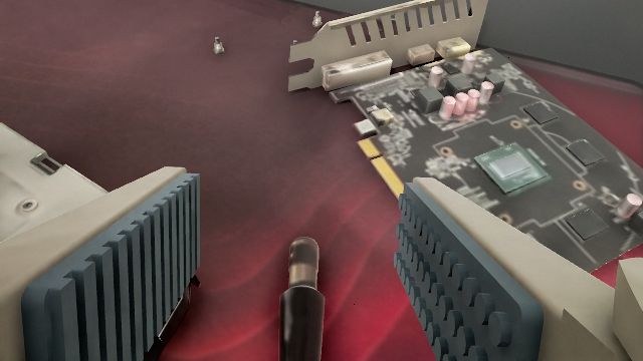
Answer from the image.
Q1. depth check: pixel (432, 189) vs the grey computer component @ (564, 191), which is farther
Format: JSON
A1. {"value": "grey computer component @ (564, 191)"}

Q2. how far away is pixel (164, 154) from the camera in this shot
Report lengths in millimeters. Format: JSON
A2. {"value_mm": 224}

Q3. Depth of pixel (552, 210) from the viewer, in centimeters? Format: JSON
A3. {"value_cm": 20.7}

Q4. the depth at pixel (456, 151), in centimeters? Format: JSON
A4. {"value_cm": 22.8}

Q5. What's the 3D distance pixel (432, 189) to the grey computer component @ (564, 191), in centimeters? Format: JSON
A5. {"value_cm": 15.7}

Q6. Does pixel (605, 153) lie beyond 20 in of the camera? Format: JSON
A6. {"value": false}

